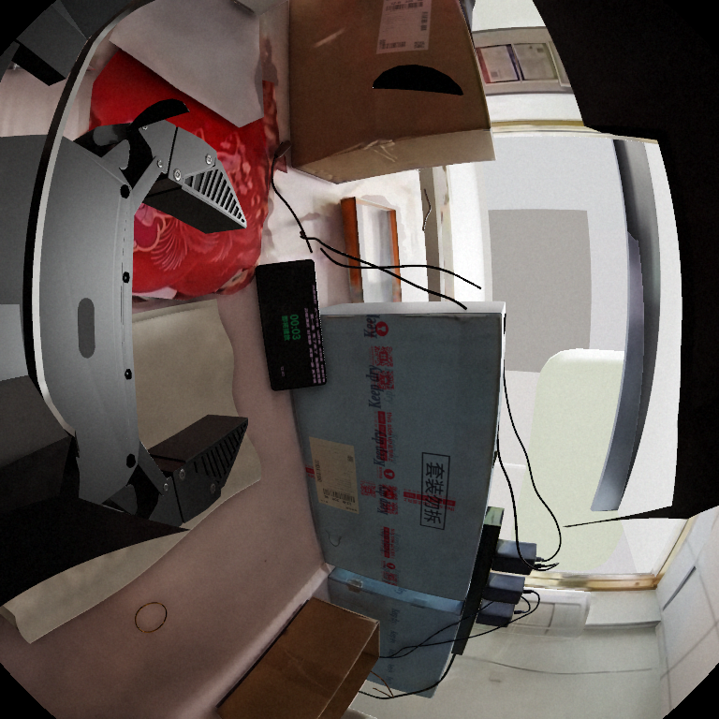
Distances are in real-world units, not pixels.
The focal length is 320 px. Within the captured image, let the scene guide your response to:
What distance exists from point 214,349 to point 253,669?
492 mm

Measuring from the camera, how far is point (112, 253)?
0.058 m

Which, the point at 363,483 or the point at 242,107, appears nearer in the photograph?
the point at 242,107

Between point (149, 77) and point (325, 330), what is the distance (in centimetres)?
35.2

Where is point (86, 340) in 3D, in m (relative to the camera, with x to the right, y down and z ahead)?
(-0.059, -0.004, 0.053)

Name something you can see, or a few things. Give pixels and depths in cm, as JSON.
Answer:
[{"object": "light blue carton", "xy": [373, 432], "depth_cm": 39.3}, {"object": "brown carton", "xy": [303, 670], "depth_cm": 32.4}, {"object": "black cables", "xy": [281, 149], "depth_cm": 35.6}, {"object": "black smartphone", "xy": [299, 351], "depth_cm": 38.6}]

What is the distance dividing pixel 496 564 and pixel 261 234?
0.553 meters

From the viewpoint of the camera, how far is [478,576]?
406 millimetres

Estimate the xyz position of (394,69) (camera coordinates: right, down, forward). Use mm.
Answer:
(2, -18, 15)

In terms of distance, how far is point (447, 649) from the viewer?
1.439ft

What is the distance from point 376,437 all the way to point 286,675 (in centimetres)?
41.0

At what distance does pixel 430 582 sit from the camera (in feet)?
1.385

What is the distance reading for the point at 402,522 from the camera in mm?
414

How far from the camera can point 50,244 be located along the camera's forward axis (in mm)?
39

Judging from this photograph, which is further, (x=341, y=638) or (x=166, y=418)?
(x=341, y=638)

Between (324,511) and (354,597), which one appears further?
(354,597)

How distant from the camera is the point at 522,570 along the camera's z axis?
363 mm

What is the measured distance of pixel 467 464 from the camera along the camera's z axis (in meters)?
0.349
